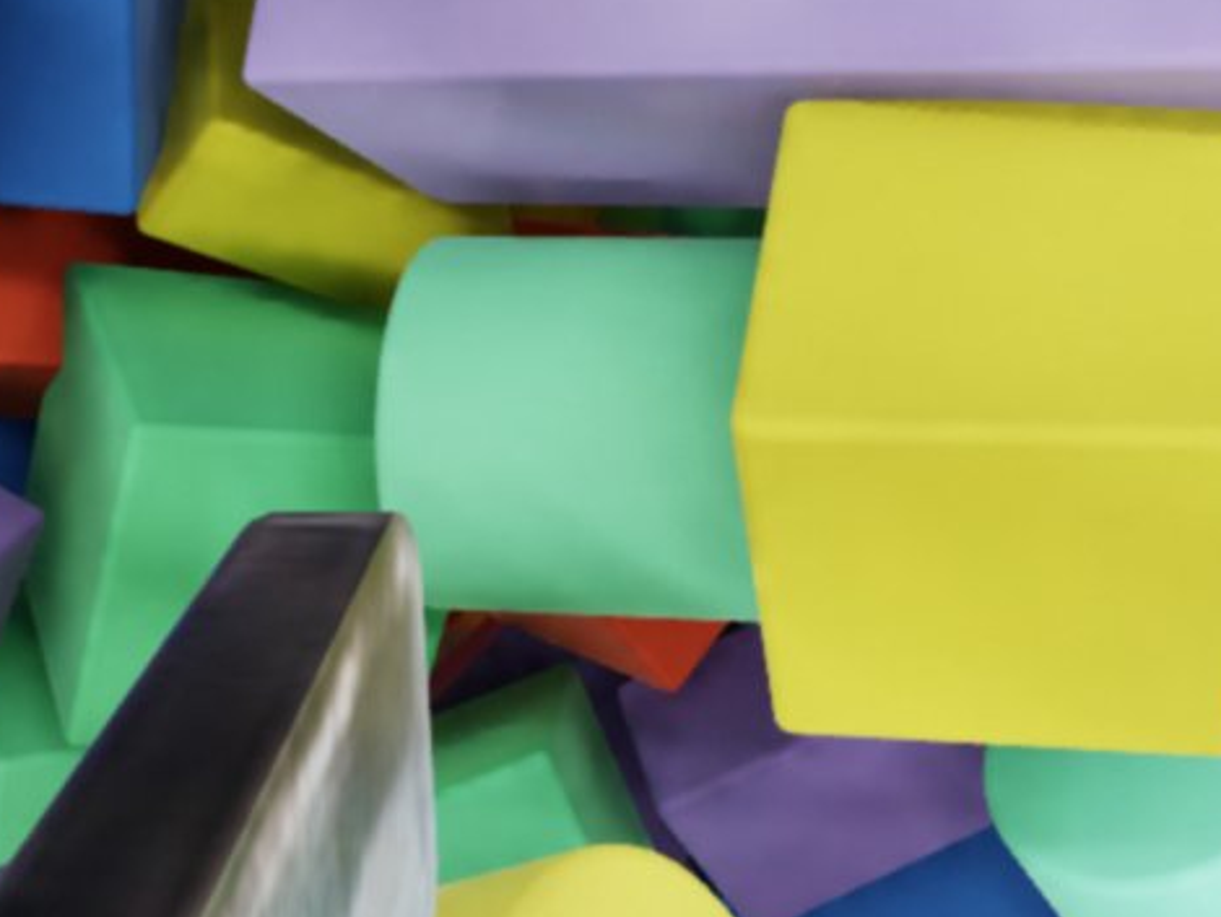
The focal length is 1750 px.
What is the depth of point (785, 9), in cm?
13.6
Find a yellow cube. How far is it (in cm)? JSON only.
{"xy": [991, 489], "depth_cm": 11.5}
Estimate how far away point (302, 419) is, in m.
0.165
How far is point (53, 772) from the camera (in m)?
0.175
